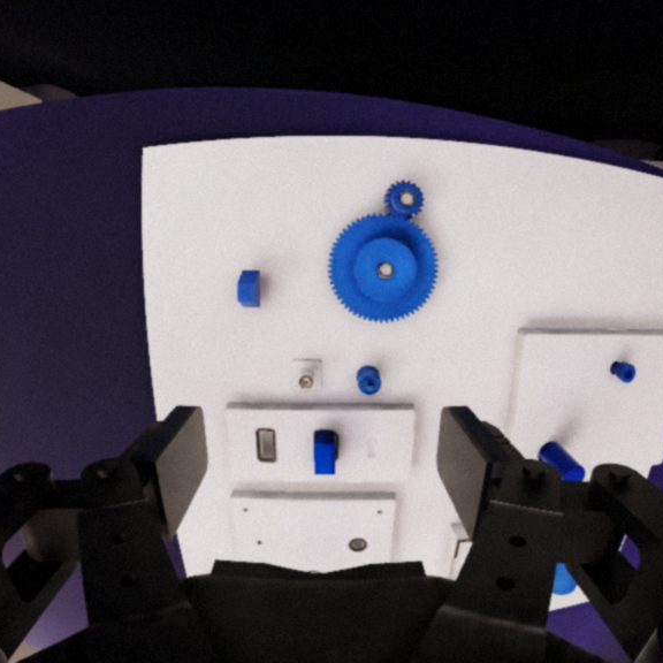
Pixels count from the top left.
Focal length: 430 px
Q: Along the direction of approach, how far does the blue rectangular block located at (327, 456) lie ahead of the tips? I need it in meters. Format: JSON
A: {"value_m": 0.105}
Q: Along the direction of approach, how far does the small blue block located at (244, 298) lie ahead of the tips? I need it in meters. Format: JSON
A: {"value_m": 0.105}
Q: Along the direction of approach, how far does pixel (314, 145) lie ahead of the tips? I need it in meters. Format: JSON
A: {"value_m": 0.129}
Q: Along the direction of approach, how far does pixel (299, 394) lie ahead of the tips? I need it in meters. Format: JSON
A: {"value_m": 0.131}
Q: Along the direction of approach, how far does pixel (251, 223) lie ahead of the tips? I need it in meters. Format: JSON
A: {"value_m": 0.130}
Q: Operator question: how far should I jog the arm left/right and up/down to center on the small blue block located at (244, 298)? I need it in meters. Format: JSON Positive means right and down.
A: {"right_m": -0.041, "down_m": -0.028}
